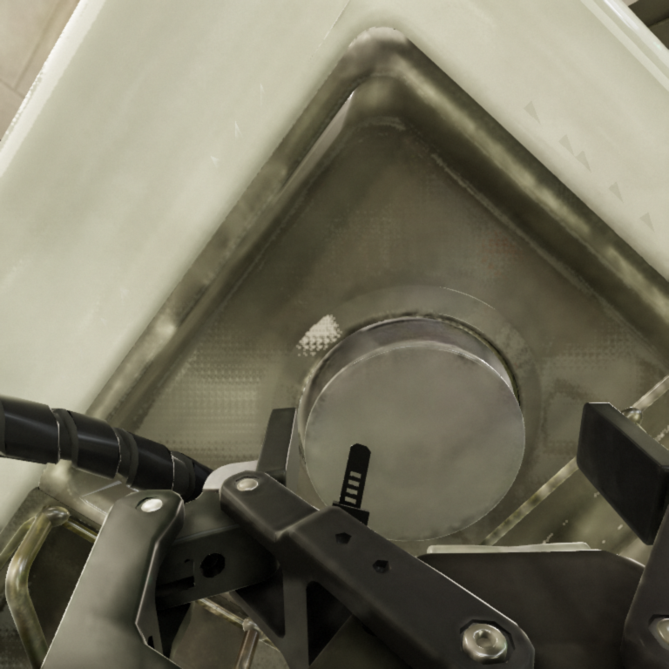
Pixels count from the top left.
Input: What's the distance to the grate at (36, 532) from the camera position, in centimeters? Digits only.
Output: 20.7
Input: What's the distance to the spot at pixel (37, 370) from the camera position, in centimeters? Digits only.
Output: 20.0
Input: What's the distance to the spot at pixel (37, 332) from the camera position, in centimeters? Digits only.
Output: 19.2
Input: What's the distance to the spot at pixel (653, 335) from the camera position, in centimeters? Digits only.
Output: 22.0
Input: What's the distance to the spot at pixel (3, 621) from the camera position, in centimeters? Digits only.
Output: 26.6
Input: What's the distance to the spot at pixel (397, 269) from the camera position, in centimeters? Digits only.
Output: 21.4
